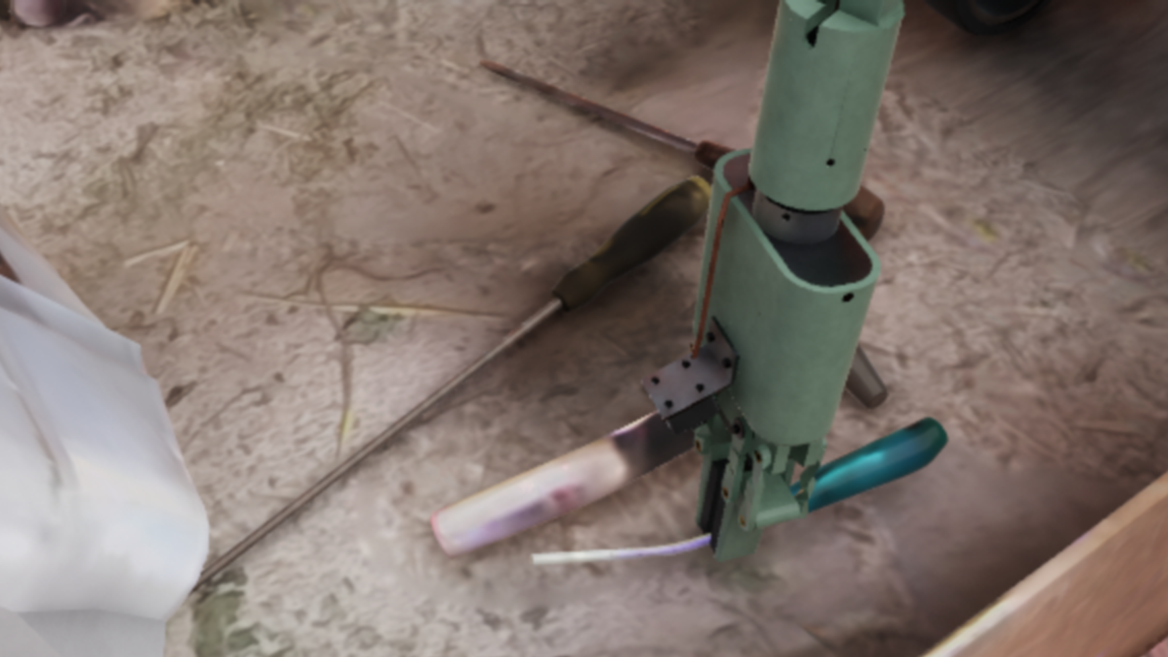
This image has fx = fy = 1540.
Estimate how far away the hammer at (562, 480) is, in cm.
82.7
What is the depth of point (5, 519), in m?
0.410
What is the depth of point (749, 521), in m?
0.732
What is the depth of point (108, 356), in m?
0.525
